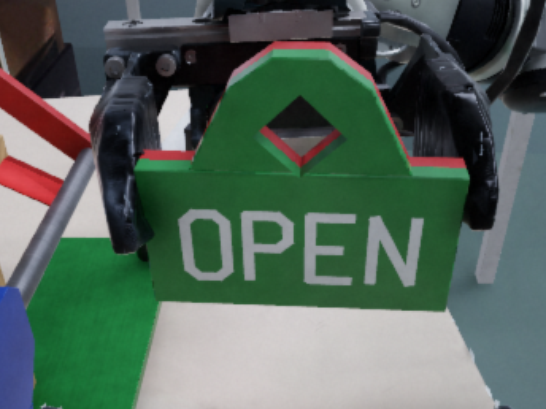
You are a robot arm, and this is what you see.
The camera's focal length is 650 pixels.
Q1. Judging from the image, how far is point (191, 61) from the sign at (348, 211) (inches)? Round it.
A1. around 3 inches

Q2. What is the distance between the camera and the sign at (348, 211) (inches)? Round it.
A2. around 5 inches

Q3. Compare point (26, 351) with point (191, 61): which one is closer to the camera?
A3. point (191, 61)

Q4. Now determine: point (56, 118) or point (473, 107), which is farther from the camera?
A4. point (56, 118)

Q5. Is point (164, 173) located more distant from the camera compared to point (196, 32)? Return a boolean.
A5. false

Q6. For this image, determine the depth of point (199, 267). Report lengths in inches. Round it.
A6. around 6 inches

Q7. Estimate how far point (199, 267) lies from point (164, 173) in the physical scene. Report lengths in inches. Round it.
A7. around 1 inch

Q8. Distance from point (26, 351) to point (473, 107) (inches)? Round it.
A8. around 7 inches

